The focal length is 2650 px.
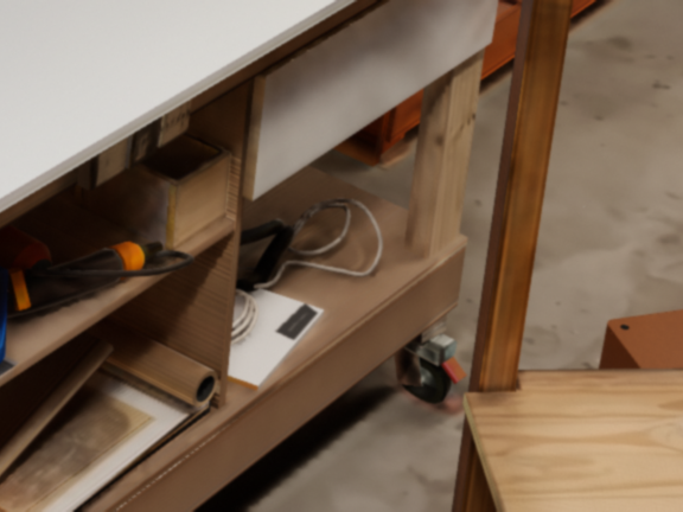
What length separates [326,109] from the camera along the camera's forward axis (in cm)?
321.3

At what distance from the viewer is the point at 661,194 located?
4.367 m

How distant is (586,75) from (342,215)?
3.526ft

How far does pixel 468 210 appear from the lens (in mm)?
4268

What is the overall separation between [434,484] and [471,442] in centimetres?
58.4

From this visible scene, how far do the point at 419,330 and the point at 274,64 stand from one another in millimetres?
729

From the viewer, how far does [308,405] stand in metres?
3.495

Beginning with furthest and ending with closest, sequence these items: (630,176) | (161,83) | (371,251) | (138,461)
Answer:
(630,176) > (371,251) > (138,461) > (161,83)

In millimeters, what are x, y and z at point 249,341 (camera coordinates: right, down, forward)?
(-119, 112, 3440)

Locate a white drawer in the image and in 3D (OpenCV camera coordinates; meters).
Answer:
(308, 90), at (-0.039, -0.197, 3.155)

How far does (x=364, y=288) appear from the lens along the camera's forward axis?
3.586 meters

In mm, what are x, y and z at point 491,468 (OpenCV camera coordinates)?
(166, 236, 2926)

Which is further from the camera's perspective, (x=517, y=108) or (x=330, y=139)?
(x=330, y=139)

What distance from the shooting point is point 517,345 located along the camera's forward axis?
9.903 feet

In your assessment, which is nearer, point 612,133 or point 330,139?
point 330,139

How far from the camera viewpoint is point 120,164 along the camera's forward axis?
2.830 m

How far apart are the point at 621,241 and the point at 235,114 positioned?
1.281 m

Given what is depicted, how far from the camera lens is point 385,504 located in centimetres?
361.6
